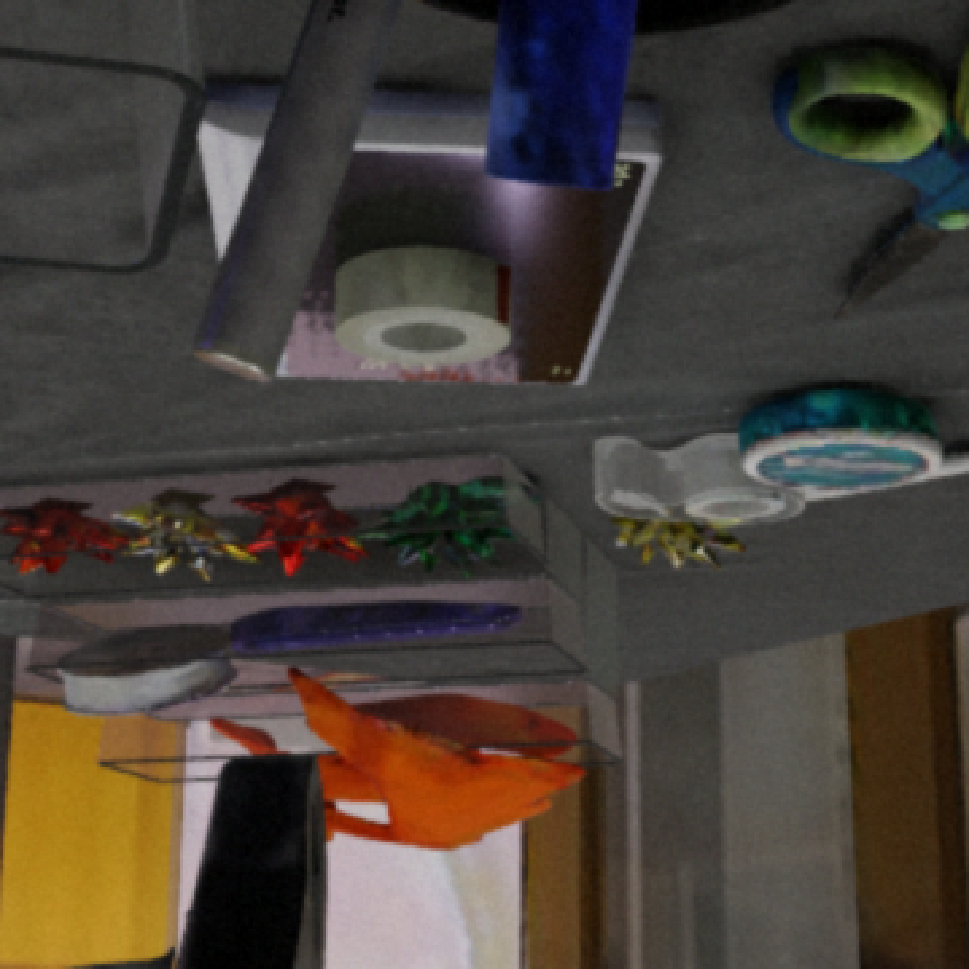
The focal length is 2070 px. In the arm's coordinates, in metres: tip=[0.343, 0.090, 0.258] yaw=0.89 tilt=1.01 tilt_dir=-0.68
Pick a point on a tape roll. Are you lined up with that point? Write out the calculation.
Tape roll: at (388, 305)
Going straight down, the gripper lands: above the picture
Offset right in the picture ≈ -0.035 m
Offset up in the picture ≈ -0.392 m
Picture right, in the arm's axes = (cos(yaw), sin(yaw)) = (cos(0.89), sin(0.89)) = (0.629, 0.777)
Picture up, in the arm's axes = (-sin(yaw), cos(yaw)) = (-0.777, 0.629)
Move = offset right · picture right + offset up · picture up = -0.035 · (0.629, 0.777) + (-0.392) · (-0.777, 0.629) = (0.283, -0.274) m
Target = tip + move = (0.343, 0.090) + (0.283, -0.274) = (0.626, -0.184) m
Distance to move = √(0.283² + (-0.274)²) = 0.394 m
Lined up (within 0.02 m)? 0.394 ≥ 0.02, so no
